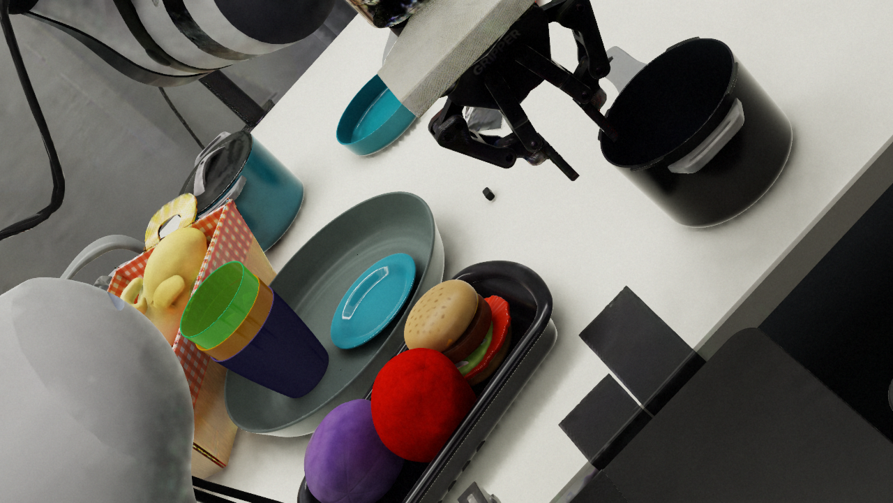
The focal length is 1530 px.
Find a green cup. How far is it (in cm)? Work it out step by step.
Location: (219, 291)
Edge pixels: (192, 341), (246, 268)
Apparent span = √((246 - 192)² + (341 - 268)²) = 91 px
Actual span ≈ 7.5 cm
Depth = focal length · actual span / apparent span = 1530 · 7.5 / 91 = 126.1 cm
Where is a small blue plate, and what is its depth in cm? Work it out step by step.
Location: (359, 325)
Edge pixels: (334, 345), (411, 257)
Apparent span = √((411 - 334)² + (345 - 257)²) = 117 px
Actual span ≈ 10.0 cm
Depth = focal length · actual span / apparent span = 1530 · 10.0 / 117 = 130.8 cm
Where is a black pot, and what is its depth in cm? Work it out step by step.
Location: (681, 137)
Edge pixels: (623, 175), (747, 70)
Apparent span = √((747 - 623)² + (175 - 70)²) = 162 px
Actual span ≈ 10.9 cm
Depth = focal length · actual span / apparent span = 1530 · 10.9 / 162 = 102.9 cm
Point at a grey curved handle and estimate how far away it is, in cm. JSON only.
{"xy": [99, 246], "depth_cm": 155.9}
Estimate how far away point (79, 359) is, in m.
0.57
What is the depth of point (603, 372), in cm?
105.2
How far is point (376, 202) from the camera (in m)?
1.38
